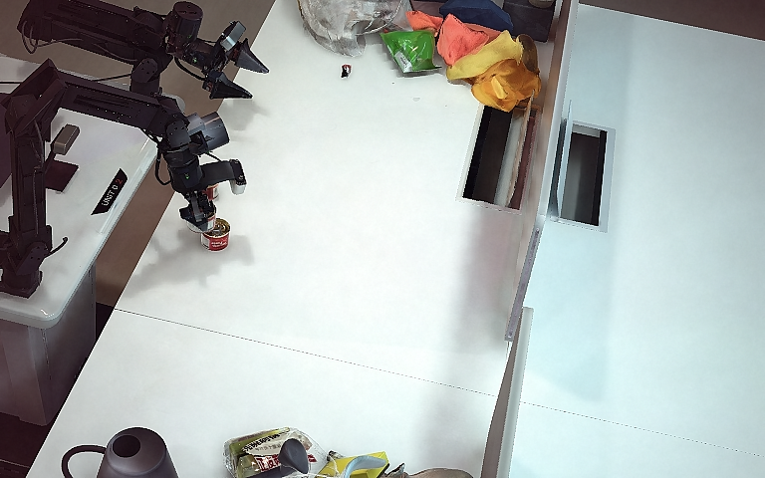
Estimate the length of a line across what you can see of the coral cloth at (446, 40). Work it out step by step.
Physical size ≈ 9.5 cm
Opposite edges: (441, 55), (455, 17)
Size in the image = √((455 - 441)² + (55 - 17)²) = 40 px
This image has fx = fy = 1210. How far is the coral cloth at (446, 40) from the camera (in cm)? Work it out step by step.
Depth = focal length × physical size / size in the image = 1210 × 9.5 / 40 = 287.4 cm
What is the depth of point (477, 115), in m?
2.725
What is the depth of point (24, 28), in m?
2.525
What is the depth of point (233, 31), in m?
2.432
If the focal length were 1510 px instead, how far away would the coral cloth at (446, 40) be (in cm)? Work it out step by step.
Depth = focal length × physical size / size in the image = 1510 × 9.5 / 40 = 358.6 cm
